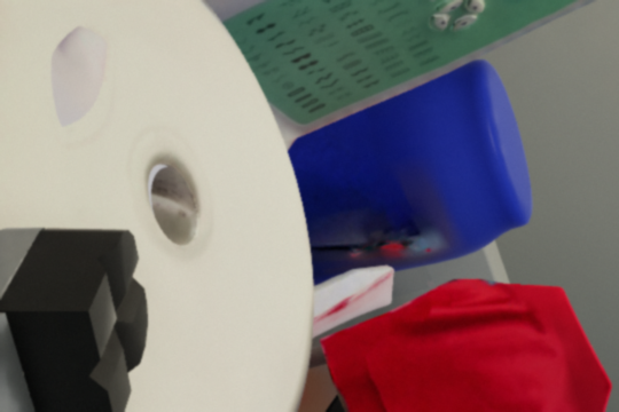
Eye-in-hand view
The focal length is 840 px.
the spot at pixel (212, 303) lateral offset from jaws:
45 mm left
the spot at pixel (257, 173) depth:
214 mm
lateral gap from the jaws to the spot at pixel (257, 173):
39 mm left
